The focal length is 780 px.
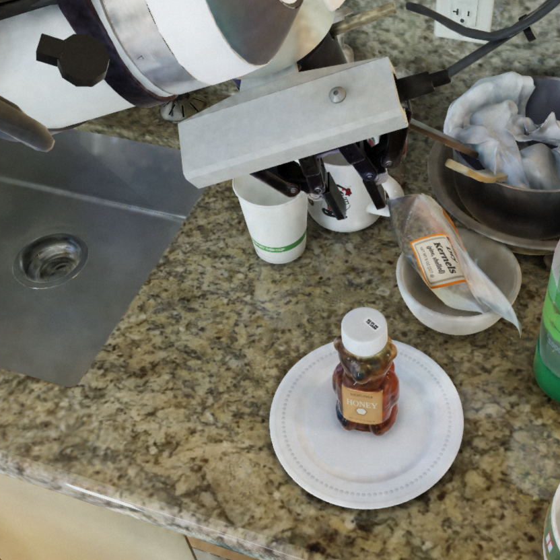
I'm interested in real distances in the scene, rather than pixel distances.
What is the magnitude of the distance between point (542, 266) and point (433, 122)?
274mm

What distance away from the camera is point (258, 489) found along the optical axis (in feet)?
2.44

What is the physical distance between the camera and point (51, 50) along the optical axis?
17.0cm

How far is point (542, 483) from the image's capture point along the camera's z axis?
0.72 m

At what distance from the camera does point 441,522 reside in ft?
2.31

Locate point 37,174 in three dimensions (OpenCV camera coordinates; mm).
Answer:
(-393, -172, 1290)

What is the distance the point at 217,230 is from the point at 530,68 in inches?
17.11

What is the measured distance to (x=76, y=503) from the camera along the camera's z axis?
0.91 metres

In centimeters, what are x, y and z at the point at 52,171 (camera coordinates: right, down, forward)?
(-36.2, -17.5, 126.8)

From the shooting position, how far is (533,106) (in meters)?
0.93

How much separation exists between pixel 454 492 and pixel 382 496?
0.223ft

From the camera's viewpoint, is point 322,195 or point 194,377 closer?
point 322,195

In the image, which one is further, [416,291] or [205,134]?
[416,291]

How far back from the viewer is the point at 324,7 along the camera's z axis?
0.46 meters

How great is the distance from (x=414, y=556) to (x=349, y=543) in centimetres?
5.8

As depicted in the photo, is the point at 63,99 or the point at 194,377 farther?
the point at 194,377

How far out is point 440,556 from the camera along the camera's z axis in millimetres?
685
